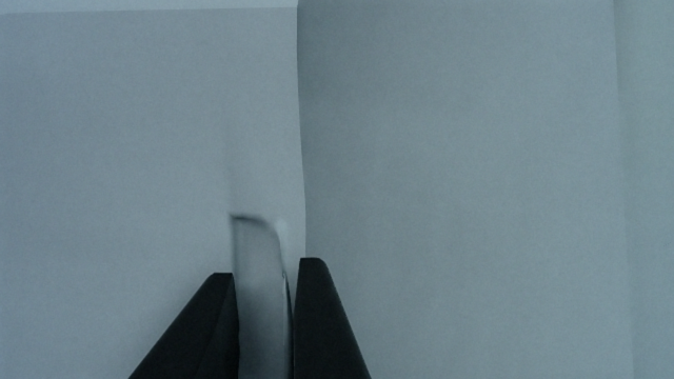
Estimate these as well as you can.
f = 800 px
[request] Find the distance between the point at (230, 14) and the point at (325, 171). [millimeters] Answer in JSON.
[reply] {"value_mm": 87}
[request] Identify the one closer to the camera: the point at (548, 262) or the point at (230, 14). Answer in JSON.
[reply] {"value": "point at (230, 14)"}
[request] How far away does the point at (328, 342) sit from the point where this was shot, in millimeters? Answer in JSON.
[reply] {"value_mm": 85}
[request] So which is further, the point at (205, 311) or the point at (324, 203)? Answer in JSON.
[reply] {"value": "point at (324, 203)"}
